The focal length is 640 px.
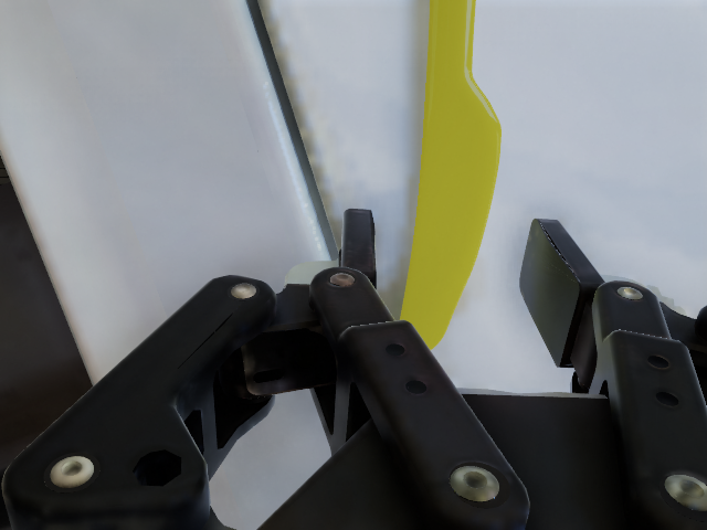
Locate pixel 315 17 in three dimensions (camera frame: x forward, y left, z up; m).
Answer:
(0.180, 0.011, 0.070)

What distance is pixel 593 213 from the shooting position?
7.32 inches

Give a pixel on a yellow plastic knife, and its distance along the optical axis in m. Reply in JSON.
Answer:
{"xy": [435, 250], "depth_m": 0.185}

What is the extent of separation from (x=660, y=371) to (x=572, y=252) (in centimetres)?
5.5

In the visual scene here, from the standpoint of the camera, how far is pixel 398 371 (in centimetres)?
9.2

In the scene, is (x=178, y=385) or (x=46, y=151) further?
(x=46, y=151)

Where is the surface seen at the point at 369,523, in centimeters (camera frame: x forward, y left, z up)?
(7.6, -0.2, -3.1)

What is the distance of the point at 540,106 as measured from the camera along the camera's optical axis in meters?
0.183

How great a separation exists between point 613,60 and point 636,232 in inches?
1.96

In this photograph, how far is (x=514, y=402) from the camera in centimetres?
9.8

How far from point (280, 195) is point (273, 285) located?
2.7 centimetres

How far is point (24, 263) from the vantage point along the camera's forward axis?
110.7 centimetres

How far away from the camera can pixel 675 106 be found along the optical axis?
182 mm

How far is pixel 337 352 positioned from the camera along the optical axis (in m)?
0.106

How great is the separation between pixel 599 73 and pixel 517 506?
0.480 ft

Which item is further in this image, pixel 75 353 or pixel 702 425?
pixel 75 353

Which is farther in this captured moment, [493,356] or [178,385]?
[493,356]

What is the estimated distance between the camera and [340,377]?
0.347ft
